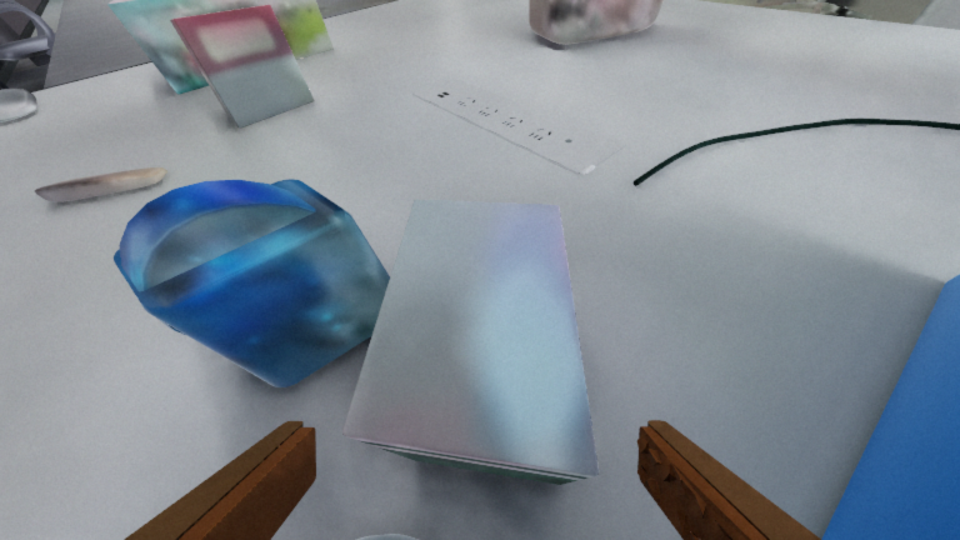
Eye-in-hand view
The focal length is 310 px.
For the TCP to aim directly at the carton at (514,396), the required in-plane correction is 1.1 centimetres right and 0.4 centimetres up.
For the TCP to aim directly at the spot at pixel (3,454), the required in-plane correction is 24.9 centimetres left and 5.8 centimetres down.
The approach-axis offset between the TCP and the carton at (514,396) is 1.9 centimetres.
